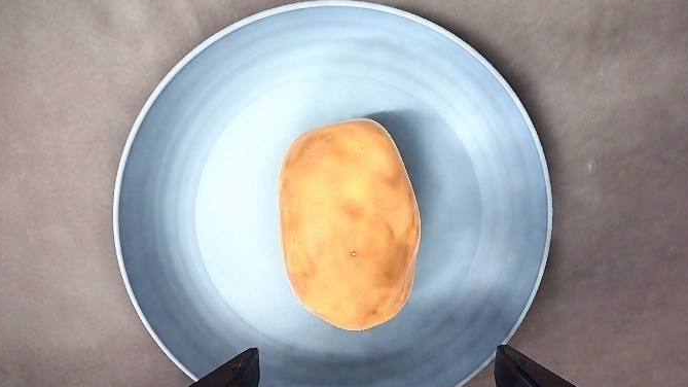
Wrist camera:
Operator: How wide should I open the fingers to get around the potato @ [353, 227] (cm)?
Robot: roughly 5.6 cm
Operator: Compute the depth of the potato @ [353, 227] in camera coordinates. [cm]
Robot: roughly 17.3 cm
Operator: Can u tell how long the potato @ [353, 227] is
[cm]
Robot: roughly 8.6 cm
